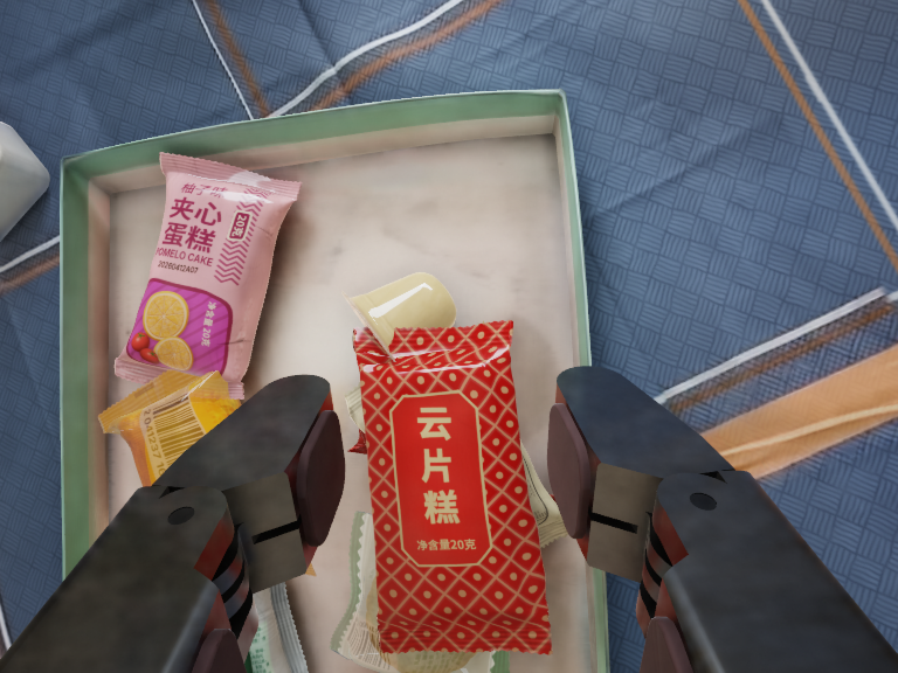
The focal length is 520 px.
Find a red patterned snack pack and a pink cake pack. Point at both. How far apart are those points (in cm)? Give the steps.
Red patterned snack pack: at (485, 574), depth ≈ 18.1 cm
Pink cake pack: at (207, 241), depth ≈ 22.5 cm
Gap in the image plane ≈ 17.1 cm
Depth gap = 22.5 - 18.1 = 4.4 cm
Total distance = √(gap in the image plane² + depth gap²) = √(17.1² + 4.4²) = 17.7 cm
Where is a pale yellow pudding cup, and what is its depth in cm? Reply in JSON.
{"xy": [381, 313], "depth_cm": 20.3}
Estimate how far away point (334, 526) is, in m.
0.24
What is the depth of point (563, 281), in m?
0.23
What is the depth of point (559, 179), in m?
0.23
